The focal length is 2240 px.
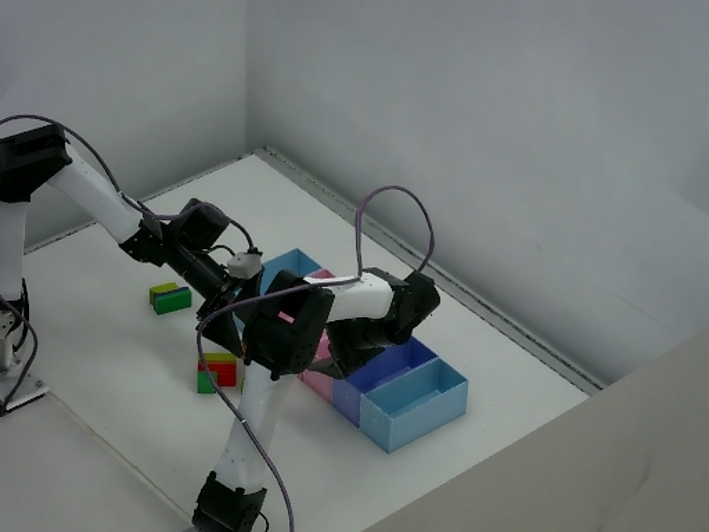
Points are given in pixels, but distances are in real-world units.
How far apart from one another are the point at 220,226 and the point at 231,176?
622 millimetres

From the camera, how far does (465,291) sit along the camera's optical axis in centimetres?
396.9

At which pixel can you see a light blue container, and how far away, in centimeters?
(439, 401), 360.5 centimeters

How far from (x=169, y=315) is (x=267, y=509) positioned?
510 millimetres

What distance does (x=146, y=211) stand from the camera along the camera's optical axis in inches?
138.54

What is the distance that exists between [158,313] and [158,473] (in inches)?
15.75

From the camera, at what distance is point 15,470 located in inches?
138.67

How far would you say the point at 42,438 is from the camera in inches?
141.12

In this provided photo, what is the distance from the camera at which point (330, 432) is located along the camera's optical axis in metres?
3.623

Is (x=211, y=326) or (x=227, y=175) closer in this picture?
(x=211, y=326)

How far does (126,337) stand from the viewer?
149.50 inches

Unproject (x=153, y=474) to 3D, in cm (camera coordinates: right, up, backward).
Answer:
(-31.8, -32.9, -352.8)

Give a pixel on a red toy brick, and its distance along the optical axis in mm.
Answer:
(222, 371), 3687 mm

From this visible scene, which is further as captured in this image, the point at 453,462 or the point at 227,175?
the point at 227,175

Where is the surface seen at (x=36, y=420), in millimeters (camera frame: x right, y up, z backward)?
(-514, -250, -3618)

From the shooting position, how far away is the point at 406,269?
13.062 ft

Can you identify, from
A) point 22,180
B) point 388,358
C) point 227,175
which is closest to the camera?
point 22,180

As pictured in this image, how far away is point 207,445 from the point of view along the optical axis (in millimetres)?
3587

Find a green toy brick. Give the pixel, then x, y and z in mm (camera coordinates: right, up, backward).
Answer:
[177, 301], at (-304, -61, -3849)

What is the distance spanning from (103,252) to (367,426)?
0.665 m
